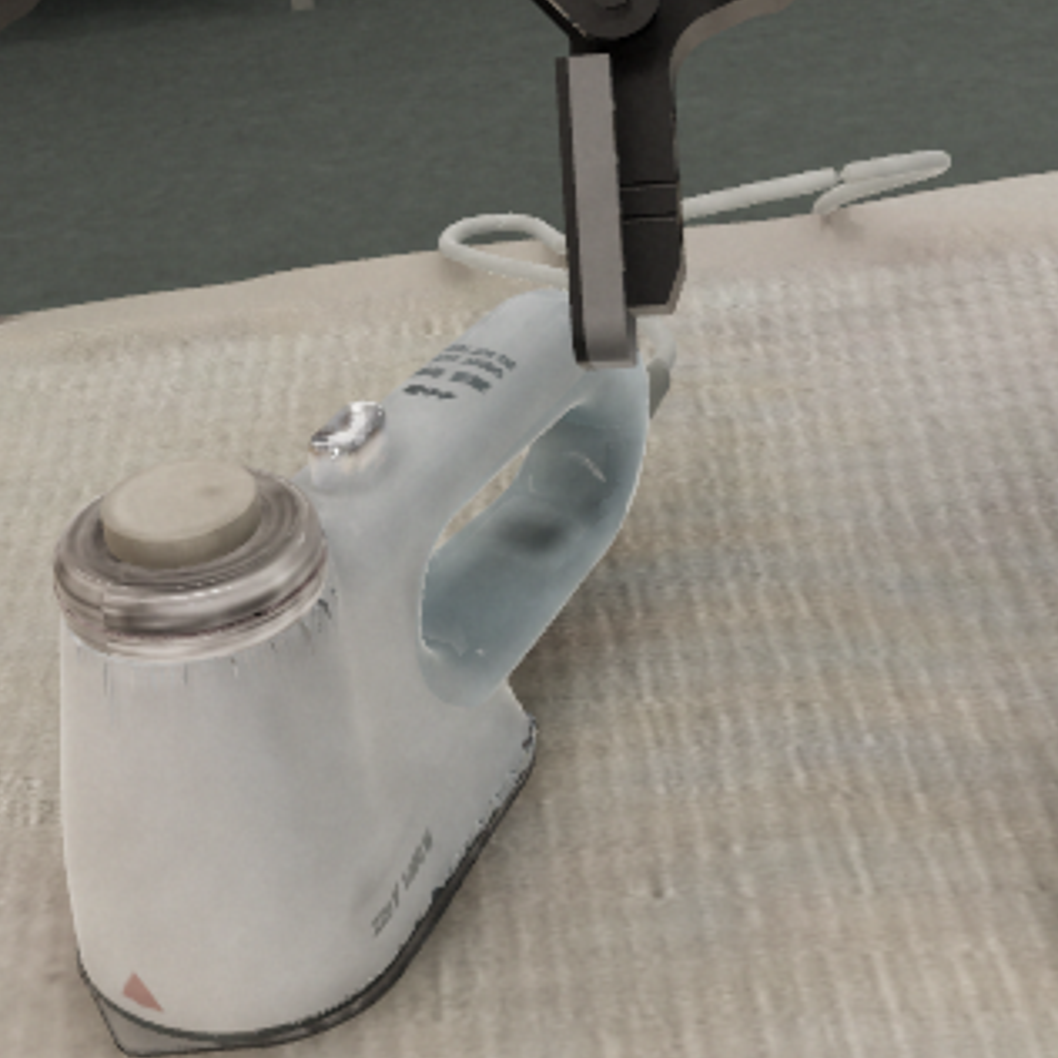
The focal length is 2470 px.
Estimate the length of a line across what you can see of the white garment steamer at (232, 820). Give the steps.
True span ≈ 15.1 cm
Edges: (145, 1057), (392, 391)
Span in pixels = √((392 - 145)² + (1057 - 391)²) = 710 px
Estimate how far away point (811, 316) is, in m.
0.738
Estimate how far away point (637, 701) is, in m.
0.578
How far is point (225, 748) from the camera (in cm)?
46.7
